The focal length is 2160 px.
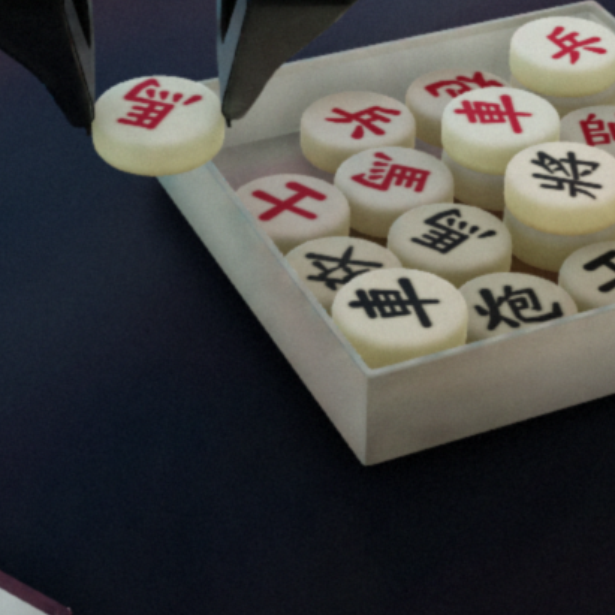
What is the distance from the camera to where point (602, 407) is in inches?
17.03

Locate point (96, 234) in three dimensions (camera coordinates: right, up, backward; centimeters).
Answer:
(-4.7, 1.6, -48.3)

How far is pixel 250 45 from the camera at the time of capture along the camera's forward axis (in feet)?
1.283

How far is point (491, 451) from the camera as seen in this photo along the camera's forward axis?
0.422 meters

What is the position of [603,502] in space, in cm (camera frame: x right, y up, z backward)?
(5.6, -3.7, -40.9)

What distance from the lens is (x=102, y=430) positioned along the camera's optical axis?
1.402ft

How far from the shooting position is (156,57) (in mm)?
548

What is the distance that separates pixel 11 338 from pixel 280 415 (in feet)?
0.200

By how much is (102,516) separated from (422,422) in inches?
2.47

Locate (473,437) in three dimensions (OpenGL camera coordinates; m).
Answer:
(0.033, -0.025, -0.425)

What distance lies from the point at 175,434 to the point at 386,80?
12.5cm

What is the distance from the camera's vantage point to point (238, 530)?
0.403 meters

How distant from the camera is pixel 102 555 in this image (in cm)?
39.8

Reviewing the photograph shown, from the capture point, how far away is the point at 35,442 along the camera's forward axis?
424mm

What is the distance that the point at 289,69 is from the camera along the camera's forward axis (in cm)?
50.0
